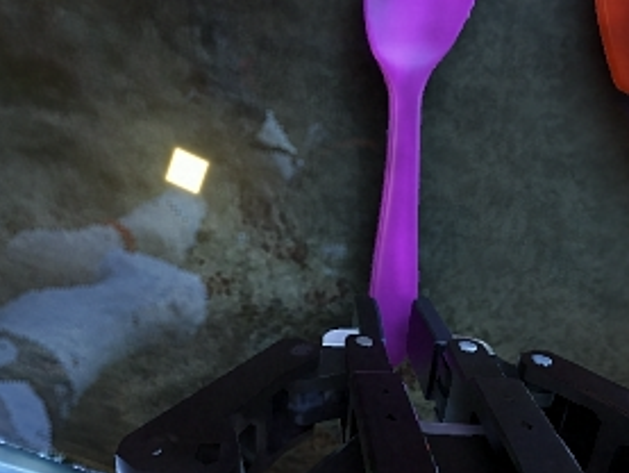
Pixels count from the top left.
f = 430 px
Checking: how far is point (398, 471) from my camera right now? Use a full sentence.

The distance between the camera and point (398, 471) comes out to 6.8 cm.

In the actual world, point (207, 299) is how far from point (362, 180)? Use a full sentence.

The direct distance between point (207, 299) and point (362, 180) works out to 7.8 cm.

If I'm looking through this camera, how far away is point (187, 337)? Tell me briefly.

The distance between the lens and point (187, 337) is 18.2 cm.

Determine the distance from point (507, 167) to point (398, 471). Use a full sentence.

A string stretched from point (507, 167) to point (398, 471) would measure 12.3 cm.

